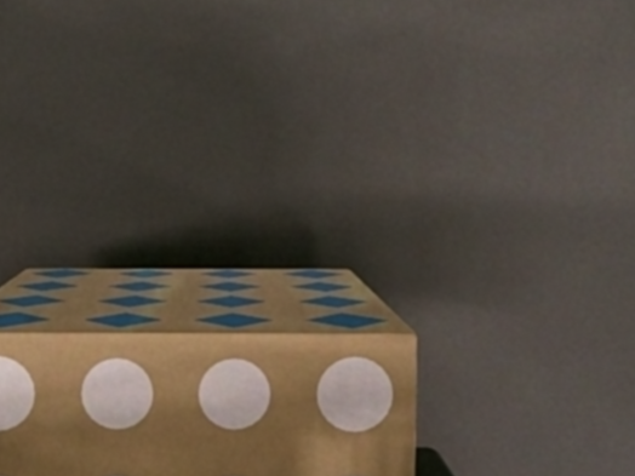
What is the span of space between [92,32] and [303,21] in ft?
0.134

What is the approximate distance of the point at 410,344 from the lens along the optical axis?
0.123 m

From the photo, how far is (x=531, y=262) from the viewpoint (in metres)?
0.198

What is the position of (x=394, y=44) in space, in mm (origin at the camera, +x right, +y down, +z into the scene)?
(15, -38, 191)

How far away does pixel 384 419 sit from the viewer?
0.407 ft

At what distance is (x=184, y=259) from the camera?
0.191 m

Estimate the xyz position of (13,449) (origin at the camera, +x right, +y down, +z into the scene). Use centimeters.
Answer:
(-3.8, 2.6, 11.9)

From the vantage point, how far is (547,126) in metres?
0.196

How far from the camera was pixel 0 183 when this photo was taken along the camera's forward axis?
186 mm

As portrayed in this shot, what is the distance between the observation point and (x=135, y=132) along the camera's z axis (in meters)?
0.188

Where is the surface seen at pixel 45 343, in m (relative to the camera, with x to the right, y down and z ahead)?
(-0.034, 0.013, 0.119)

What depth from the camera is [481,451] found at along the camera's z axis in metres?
0.201

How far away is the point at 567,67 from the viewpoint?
195 millimetres
